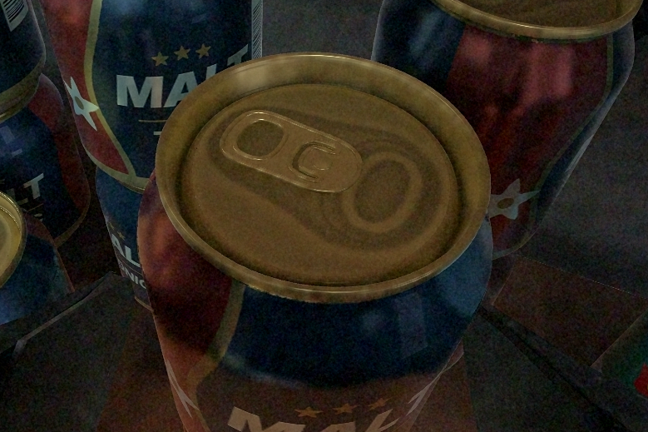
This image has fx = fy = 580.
Q1. Looking at the image, how far left or right of the fingertips is the spot at pixel (615,320) in centimeters?
A1. right: 15.1cm

Q2. Estimate the left/right move needed to align the gripper with the spot at pixel (31,235). (in centimeters)
A2. left: 9.1cm

Q3. From this vantage point, how far off is the spot at pixel (615,320) in centimeters?
A3. 28.0cm

Q4. How far from the camera would you say the spot at pixel (31,235) is in centimeters?
A4. 19.5cm

